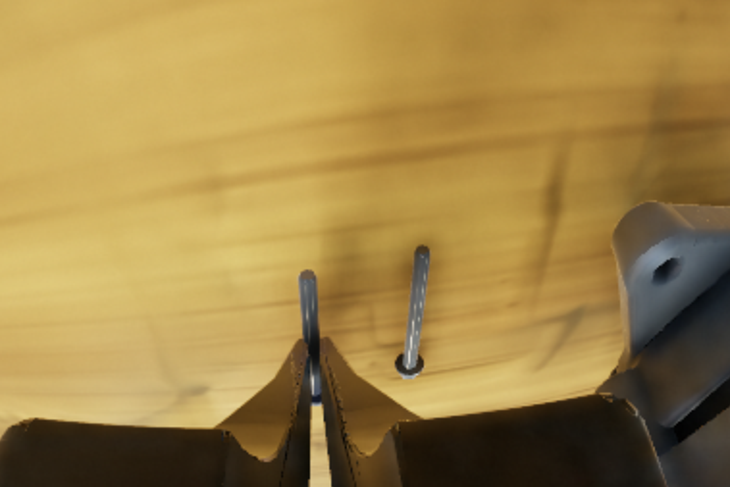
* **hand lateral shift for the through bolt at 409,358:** right: 34 mm
